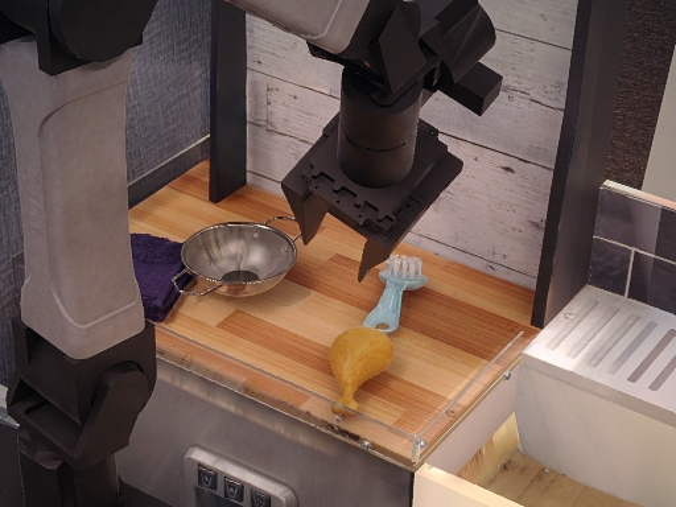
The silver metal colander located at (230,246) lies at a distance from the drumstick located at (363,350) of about 0.20 meters.
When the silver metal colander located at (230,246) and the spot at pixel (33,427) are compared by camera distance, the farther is the silver metal colander located at (230,246).
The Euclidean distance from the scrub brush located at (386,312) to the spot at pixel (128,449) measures 0.26 meters.
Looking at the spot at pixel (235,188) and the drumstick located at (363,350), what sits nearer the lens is the drumstick located at (363,350).
